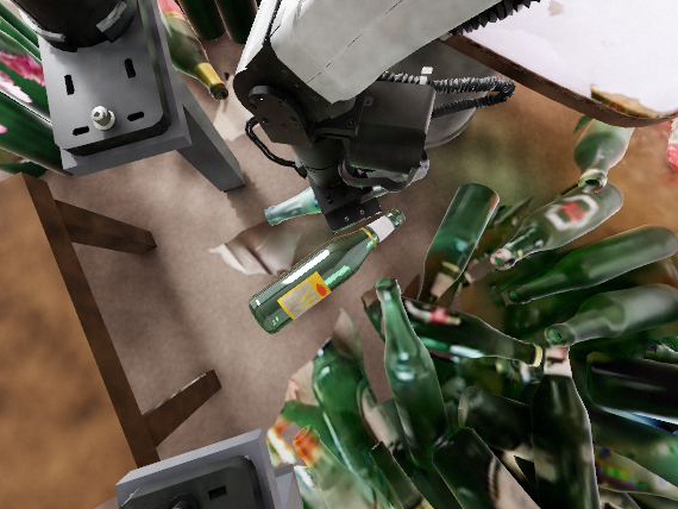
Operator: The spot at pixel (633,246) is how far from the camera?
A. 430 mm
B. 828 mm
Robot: A
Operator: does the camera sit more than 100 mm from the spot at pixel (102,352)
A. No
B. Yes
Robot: B
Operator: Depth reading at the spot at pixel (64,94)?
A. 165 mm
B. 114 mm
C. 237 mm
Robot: A
